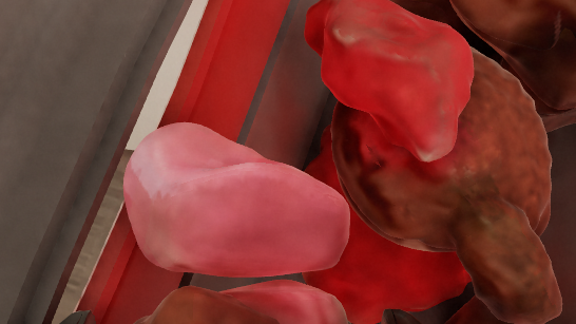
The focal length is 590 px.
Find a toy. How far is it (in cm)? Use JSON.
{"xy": [224, 223], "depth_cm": 7.7}
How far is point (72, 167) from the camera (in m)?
0.10
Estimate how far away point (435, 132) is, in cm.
10.5
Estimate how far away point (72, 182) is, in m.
0.10
